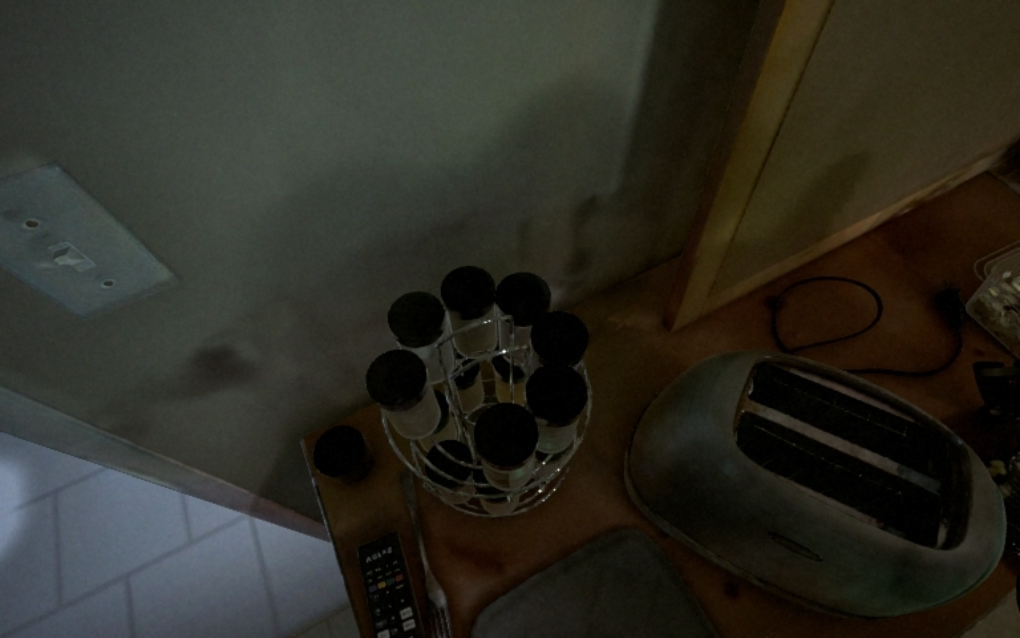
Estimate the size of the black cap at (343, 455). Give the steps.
Actual size ≈ 6.7 cm
Endpoints: (322, 434), (365, 477)
Size in the image = √((365 − 322)² + (477 − 434)²) = 61 px
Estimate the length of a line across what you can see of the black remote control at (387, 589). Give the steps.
Actual size ≈ 4.3 cm
Endpoints: (366, 595), (411, 583)
Size in the image = √((411 − 366)² + (595 − 583)²) = 47 px
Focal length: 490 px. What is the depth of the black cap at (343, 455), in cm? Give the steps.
Depth = focal length × actual size / size in the image = 490 × 6.7 / 61 = 53.8 cm
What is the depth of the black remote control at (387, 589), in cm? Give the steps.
Depth = focal length × actual size / size in the image = 490 × 4.3 / 47 = 44.8 cm
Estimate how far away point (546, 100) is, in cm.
39.8
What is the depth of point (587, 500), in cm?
53.9
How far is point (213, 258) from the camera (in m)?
0.37
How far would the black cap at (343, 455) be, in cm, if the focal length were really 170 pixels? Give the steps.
Depth = focal length × actual size / size in the image = 170 × 6.7 / 61 = 18.7 cm
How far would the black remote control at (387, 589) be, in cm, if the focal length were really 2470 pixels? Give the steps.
Depth = focal length × actual size / size in the image = 2470 × 4.3 / 47 = 226.0 cm
